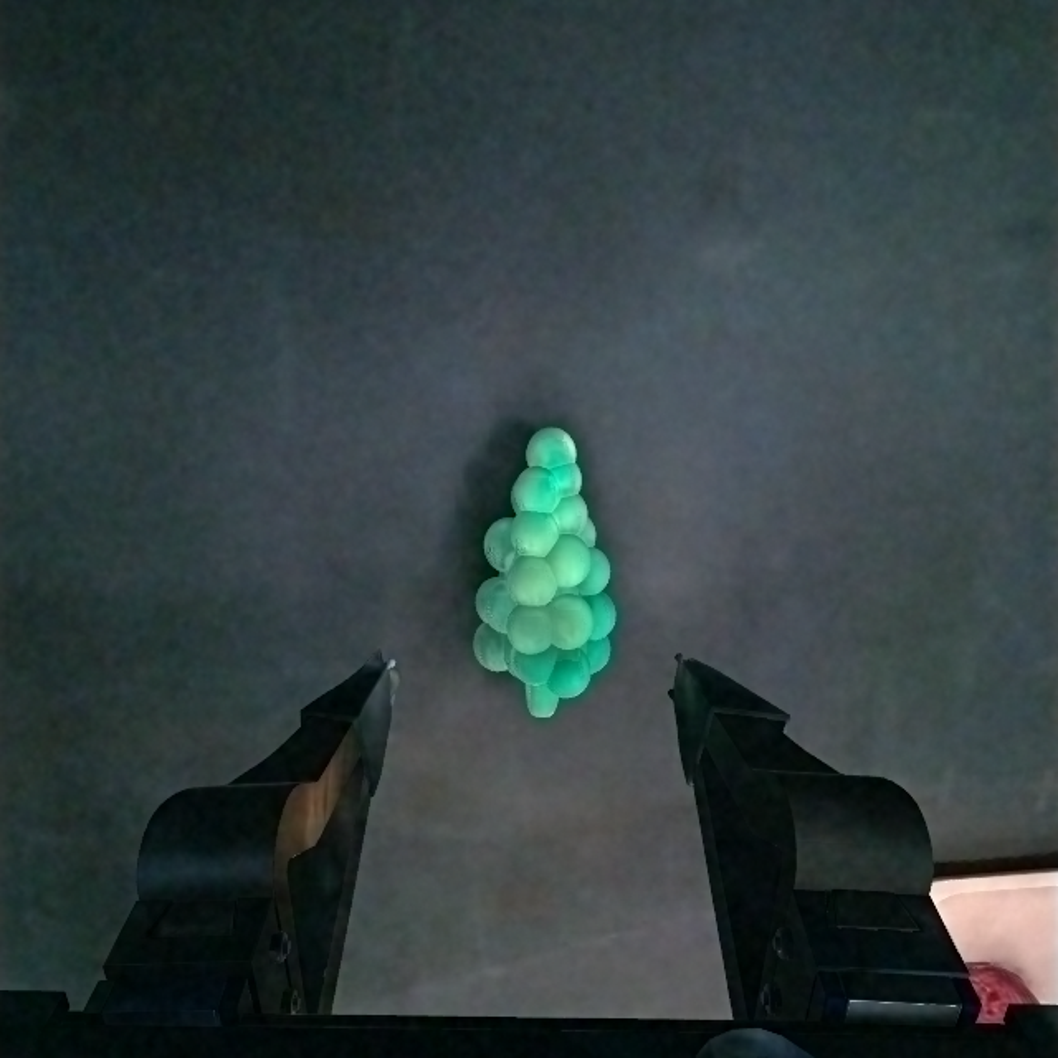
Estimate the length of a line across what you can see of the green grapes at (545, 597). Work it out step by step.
Real span ~ 8.8 cm
Edges: (538, 717), (557, 428)
Span in pixels = sqrt((557 - 538)**2 + (717 - 428)**2) = 290 px
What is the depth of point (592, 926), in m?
0.306
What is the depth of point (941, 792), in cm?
29.7
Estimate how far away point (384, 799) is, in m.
0.280
